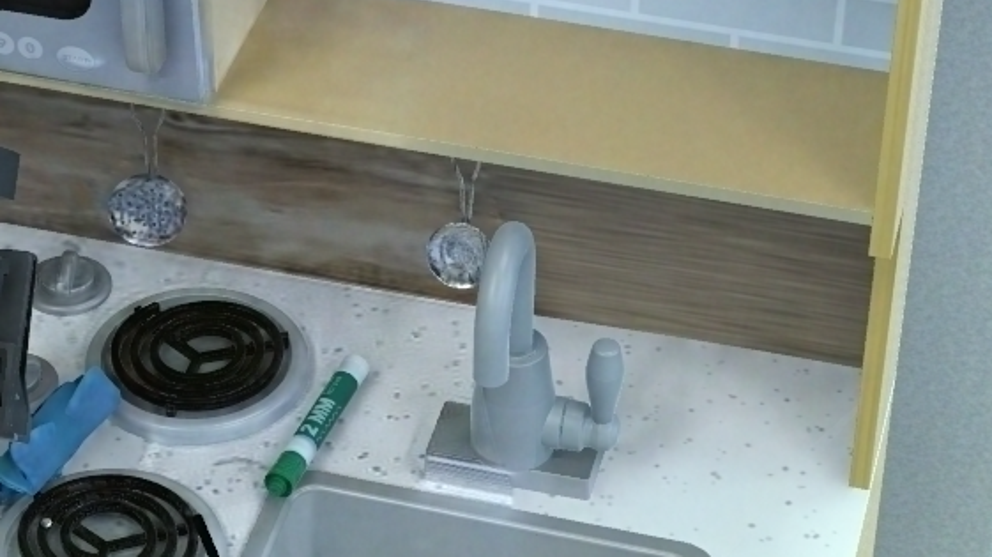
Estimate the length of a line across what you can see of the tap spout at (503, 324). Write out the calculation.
Real span ≈ 8.7 cm
Endpoints: (501, 385), (508, 223)
Apparent span = sqrt((508 - 501)^2 + (385 - 223)^2) = 162 px
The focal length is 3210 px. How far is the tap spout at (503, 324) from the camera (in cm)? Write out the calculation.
Depth = focal length * real span / apparent span = 3210 * 8.7 / 162 = 172.4 cm
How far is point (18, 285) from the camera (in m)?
1.711
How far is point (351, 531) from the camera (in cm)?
185.1
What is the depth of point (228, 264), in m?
1.998
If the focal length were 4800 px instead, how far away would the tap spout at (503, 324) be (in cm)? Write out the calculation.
Depth = focal length * real span / apparent span = 4800 * 8.7 / 162 = 257.8 cm
